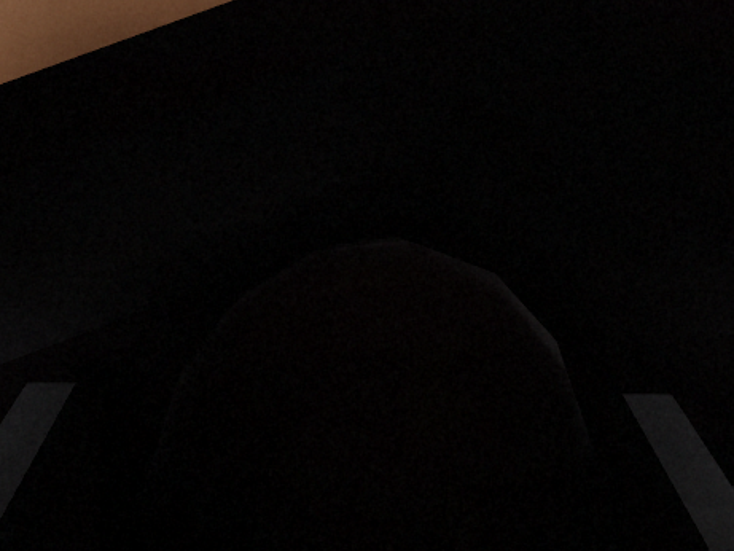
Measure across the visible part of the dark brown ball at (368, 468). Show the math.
Actual size ~ 4.4 cm
Edge pixels: (150, 468), (598, 468)
Size in pixels = 598 - 150 = 448 px
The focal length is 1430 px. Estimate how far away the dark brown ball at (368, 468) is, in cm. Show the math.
Distance from the camera = focal length * actual size / size in pixels = 1430 * 4.4 / 448 = 14.0 cm
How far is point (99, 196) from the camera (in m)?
0.111
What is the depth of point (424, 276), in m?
0.139
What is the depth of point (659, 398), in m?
0.143
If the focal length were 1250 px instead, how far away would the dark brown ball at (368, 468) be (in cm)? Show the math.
Distance from the camera = focal length * actual size / size in pixels = 1250 * 4.4 / 448 = 12.3 cm
